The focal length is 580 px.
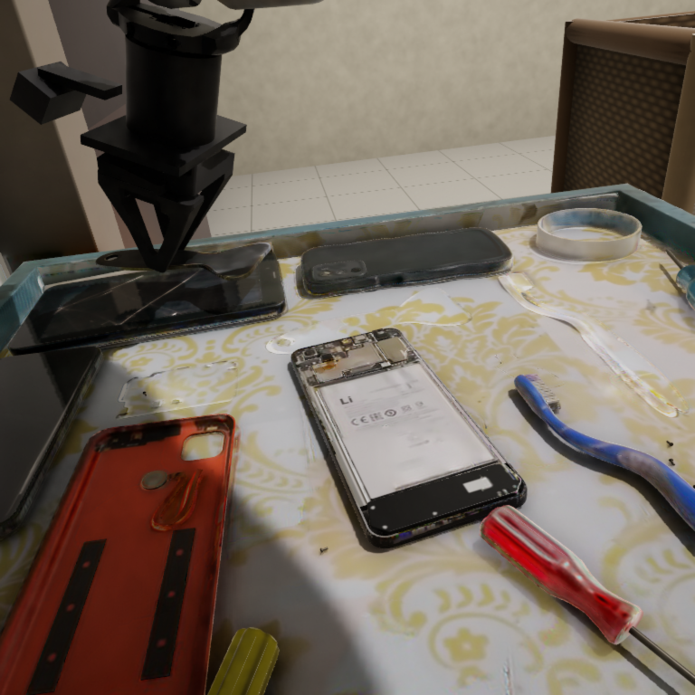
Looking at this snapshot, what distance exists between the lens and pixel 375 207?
2.162m

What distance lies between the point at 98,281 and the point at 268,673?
15.38 inches

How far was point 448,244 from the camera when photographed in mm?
490

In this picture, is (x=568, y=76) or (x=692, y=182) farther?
(x=568, y=76)

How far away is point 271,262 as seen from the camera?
1.619 ft

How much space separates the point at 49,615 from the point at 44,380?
18.0 cm

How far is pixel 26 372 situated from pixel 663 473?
0.369m

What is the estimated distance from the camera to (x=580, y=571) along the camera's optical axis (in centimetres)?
20.9

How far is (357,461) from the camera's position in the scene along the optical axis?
10.86 inches

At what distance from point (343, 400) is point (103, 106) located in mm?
593

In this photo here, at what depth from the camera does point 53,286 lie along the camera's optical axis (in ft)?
1.622

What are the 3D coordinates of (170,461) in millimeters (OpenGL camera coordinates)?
(-91, -59, -298)

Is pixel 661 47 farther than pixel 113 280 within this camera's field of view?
Yes

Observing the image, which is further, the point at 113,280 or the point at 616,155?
the point at 616,155

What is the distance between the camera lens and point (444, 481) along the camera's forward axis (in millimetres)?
259

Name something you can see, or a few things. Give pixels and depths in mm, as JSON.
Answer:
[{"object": "dark grey phone case", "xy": [451, 261], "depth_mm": 460}, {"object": "blue toothbrush", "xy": [606, 451], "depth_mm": 264}, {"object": "red screwdriver", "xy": [534, 559], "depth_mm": 215}]

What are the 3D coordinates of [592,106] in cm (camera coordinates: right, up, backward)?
(51.0, 50.3, -121.0)

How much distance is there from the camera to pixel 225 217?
223.2 centimetres
